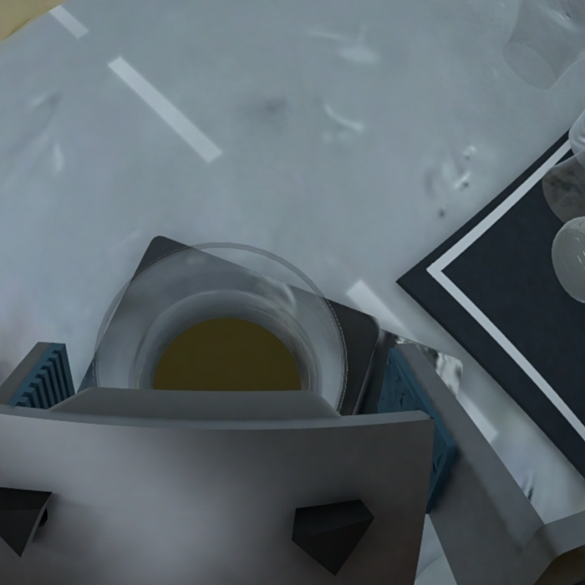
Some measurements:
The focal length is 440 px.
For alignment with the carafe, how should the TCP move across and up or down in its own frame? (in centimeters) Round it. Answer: right: 25, then up: 16
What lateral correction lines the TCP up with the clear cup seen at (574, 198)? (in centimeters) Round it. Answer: right: 24
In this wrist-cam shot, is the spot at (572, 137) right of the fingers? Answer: Yep
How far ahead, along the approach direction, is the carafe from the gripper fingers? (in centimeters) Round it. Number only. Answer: 19
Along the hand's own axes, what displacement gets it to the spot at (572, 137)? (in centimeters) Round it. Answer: right: 28, then up: 8, then forward: 20
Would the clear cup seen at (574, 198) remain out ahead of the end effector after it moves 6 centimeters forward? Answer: Yep
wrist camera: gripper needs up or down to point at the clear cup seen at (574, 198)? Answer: up
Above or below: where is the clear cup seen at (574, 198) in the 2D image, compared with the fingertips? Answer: Above
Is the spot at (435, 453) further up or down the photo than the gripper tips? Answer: Down
